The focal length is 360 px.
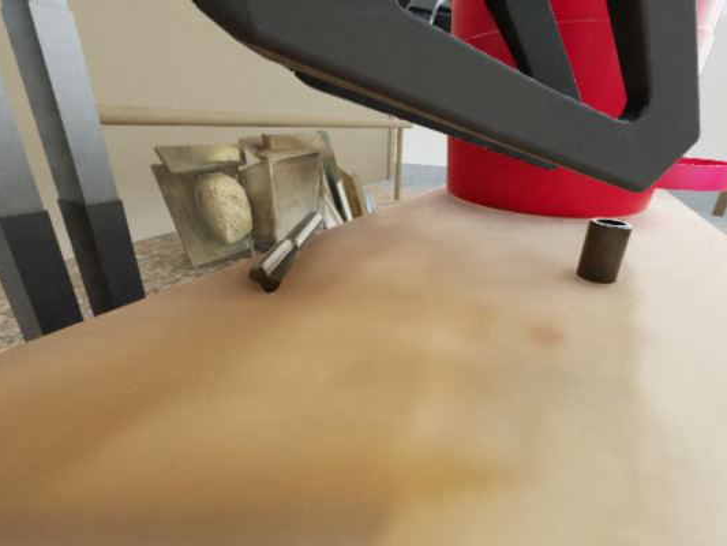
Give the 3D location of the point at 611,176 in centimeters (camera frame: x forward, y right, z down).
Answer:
(6.4, 4.7, -1.8)

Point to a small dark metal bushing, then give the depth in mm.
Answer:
[615,234], 82 mm

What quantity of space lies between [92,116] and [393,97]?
656 millimetres

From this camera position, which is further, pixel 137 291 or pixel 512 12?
pixel 137 291

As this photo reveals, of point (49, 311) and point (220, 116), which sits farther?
point (220, 116)

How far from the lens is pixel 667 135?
2.43 inches

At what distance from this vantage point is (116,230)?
23.55 inches

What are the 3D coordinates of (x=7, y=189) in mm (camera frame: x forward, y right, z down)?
(484, -443, -106)

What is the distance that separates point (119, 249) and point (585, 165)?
694mm

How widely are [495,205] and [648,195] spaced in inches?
2.66

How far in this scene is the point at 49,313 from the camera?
21.54 inches

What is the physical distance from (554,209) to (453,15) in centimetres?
10.2

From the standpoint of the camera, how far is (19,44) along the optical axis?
504 mm

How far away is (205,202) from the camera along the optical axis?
5.596 ft

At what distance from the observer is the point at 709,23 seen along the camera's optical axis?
0.404 ft

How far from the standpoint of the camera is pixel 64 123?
0.517 meters

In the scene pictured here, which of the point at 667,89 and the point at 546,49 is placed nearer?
the point at 667,89

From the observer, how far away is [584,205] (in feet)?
0.474
